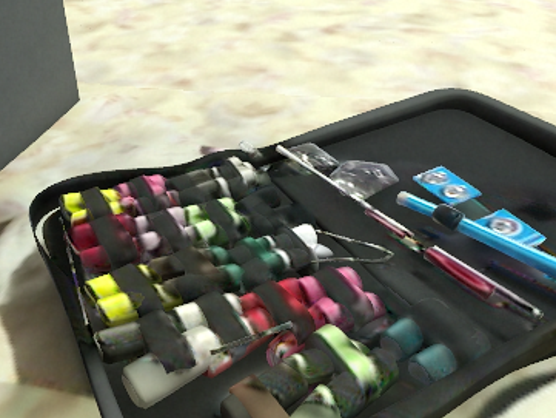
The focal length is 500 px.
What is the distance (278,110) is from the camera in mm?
368

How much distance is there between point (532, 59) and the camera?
0.429 metres

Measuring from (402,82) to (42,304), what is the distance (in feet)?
0.983

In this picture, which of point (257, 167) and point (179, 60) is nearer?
point (257, 167)

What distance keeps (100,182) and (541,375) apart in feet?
0.695

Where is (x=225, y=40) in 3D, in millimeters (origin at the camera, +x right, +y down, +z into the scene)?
(-51, -162, 475)

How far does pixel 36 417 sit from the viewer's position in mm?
184

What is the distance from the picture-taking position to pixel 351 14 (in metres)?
0.520

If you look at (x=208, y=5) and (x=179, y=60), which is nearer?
(x=179, y=60)

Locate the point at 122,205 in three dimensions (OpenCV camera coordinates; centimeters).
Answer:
(-7.5, -0.2, 23.5)

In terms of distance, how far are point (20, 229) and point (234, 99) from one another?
0.186 metres

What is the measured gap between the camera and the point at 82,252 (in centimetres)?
20.8

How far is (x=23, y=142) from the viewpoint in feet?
1.082

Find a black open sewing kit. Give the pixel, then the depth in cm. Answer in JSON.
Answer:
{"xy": [333, 296], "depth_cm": 20.0}

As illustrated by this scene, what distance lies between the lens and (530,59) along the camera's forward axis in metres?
0.429

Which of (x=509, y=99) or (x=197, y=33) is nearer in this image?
(x=509, y=99)

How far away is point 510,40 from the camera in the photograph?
463 millimetres

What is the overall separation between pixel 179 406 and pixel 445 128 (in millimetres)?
237
